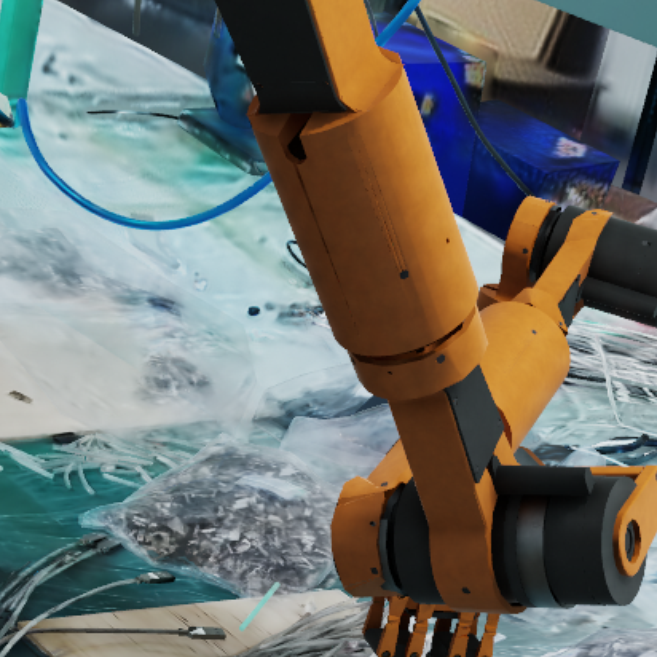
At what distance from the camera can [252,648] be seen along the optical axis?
163.1cm

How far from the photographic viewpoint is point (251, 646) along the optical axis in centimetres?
165.8

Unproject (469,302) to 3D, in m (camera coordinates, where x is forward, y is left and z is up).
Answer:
(0.971, -0.060, 0.011)

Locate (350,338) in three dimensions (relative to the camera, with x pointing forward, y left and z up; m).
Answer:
(0.970, -0.009, -0.005)

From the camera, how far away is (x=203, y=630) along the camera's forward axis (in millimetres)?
1655

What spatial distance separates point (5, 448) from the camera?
75.84 inches

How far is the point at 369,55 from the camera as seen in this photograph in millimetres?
922

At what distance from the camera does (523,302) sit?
123.9 cm

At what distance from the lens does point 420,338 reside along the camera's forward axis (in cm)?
96.1

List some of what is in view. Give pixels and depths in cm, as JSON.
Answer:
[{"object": "flat clear bag", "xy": [142, 383], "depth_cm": 208.9}]

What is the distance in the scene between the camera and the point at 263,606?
1.731 meters
